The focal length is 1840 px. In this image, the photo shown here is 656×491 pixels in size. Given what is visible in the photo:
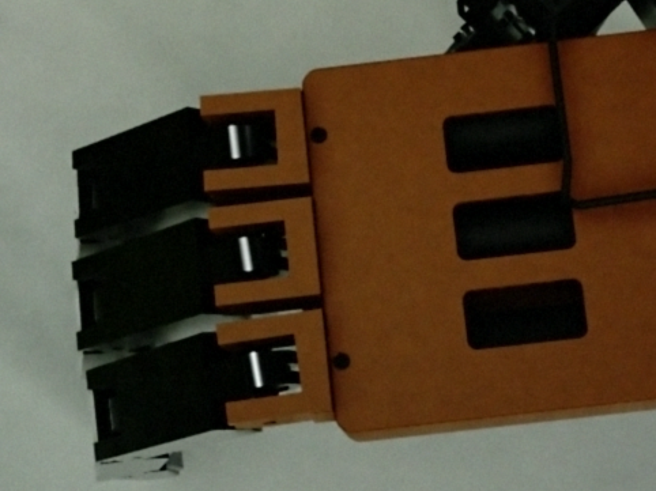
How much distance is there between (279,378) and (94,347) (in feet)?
0.28

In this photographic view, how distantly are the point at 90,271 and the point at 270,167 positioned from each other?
0.09 m

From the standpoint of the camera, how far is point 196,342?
1.909ft

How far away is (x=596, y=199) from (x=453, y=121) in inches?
2.13

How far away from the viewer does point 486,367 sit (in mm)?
564

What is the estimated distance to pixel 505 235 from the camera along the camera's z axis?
577 millimetres

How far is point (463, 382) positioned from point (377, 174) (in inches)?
2.79

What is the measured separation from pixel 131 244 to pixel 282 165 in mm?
66

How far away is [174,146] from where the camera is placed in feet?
1.96

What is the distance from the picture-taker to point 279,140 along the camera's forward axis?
579mm

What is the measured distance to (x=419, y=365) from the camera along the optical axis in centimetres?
56.6

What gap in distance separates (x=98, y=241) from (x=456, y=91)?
144mm

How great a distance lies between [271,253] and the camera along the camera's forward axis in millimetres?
579

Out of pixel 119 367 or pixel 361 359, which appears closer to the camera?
pixel 361 359

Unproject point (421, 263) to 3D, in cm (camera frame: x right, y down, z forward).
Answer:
(2.9, 0.6, 57.2)

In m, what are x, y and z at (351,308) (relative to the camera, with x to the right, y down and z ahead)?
(0.007, 0.019, 0.571)

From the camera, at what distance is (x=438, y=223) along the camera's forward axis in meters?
0.57

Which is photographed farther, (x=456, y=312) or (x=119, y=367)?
(x=119, y=367)

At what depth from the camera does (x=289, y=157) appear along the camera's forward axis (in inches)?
22.73

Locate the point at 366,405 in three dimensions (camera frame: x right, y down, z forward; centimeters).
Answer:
(1.2, 4.9, 56.5)
